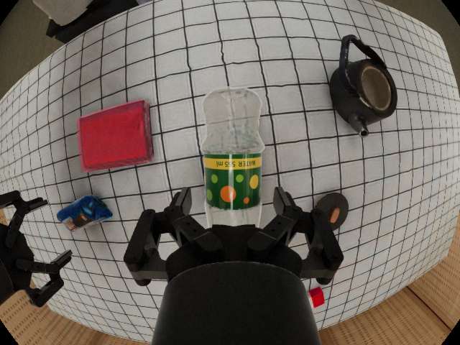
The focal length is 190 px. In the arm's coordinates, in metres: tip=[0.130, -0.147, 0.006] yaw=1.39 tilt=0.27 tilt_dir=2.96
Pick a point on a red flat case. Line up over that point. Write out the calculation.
Red flat case: pixel (132, 136)
Going straight down, the gripper lands at: (232, 184)
Error right in the picture: about -0.126 m
Error up in the picture: about 0.063 m
Picture right, in the arm's axes = (cos(yaw), sin(yaw)) = (cos(1.39), sin(1.39)) = (0.180, 0.984)
Picture up, in the arm's axes = (-sin(yaw), cos(yaw)) = (-0.984, 0.180)
Move = error right * picture right + error up * picture up = -0.126 * (0.180, 0.984) + 0.063 * (-0.984, 0.180) = (-0.085, -0.113) m
Target = tip + move = (0.130, -0.147) + (-0.085, -0.113) = (0.045, -0.260) m
Length of the move = sqrt((-0.085)^2 + (-0.113)^2) = 0.141 m
Lined up already (within 0.02 m)? 0.141 >= 0.02, so no
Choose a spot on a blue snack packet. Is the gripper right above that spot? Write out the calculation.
Blue snack packet: pixel (95, 213)
Going straight down, the gripper lands at: (232, 184)
Error right in the picture: about -0.202 m
Error up in the picture: about -0.043 m
Picture right, in the arm's axes = (cos(yaw), sin(yaw)) = (cos(1.39), sin(1.39)) = (0.180, 0.984)
Picture up, in the arm's axes = (-sin(yaw), cos(yaw)) = (-0.984, 0.180)
Move = error right * picture right + error up * picture up = -0.202 * (0.180, 0.984) + (-0.043) * (-0.984, 0.180) = (0.006, -0.207) m
Target = tip + move = (0.130, -0.147) + (0.006, -0.207) = (0.136, -0.354) m
Length of the move = sqrt(0.006^2 + (-0.207)^2) = 0.207 m
Lined up (within 0.02 m)? 0.207 >= 0.02, so no
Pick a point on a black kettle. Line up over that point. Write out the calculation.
Black kettle: pixel (370, 88)
Going straight down, the gripper lands at: (232, 184)
Error right in the picture: about 0.217 m
Error up in the picture: about 0.146 m
Picture right, in the arm's axes = (cos(yaw), sin(yaw)) = (cos(1.39), sin(1.39)) = (0.180, 0.984)
Picture up, in the arm's axes = (-sin(yaw), cos(yaw)) = (-0.984, 0.180)
Move = error right * picture right + error up * picture up = 0.217 * (0.180, 0.984) + 0.146 * (-0.984, 0.180) = (-0.105, 0.240) m
Target = tip + move = (0.130, -0.147) + (-0.105, 0.240) = (0.025, 0.093) m
Length of the move = sqrt((-0.105)^2 + 0.240^2) = 0.262 m
Lined up already (within 0.02 m)? 0.262 >= 0.02, so no
